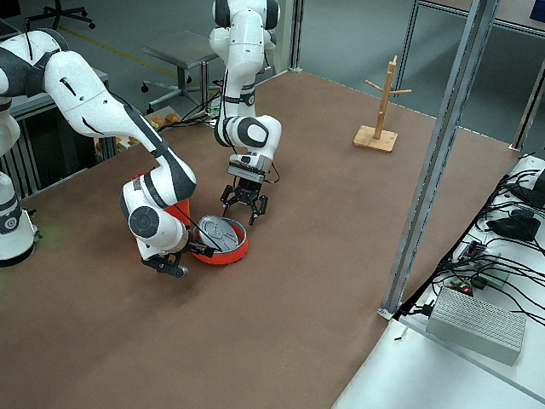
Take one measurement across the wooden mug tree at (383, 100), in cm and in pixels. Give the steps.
True size ~ 37.8 cm
Edge pixels: (372, 149), (395, 55)
Size in the image = sqrt((395 - 372)**2 + (149 - 55)**2) = 97 px
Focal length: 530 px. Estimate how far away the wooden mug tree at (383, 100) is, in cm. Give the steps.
Distance = focal length * true size / size in the image = 530 * 37.8 / 97 = 206.5 cm
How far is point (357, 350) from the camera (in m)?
1.361
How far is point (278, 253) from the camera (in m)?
1.635
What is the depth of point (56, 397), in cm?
120.8
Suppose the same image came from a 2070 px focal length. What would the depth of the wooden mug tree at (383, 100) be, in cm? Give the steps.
Distance = focal length * true size / size in the image = 2070 * 37.8 / 97 = 806.7 cm
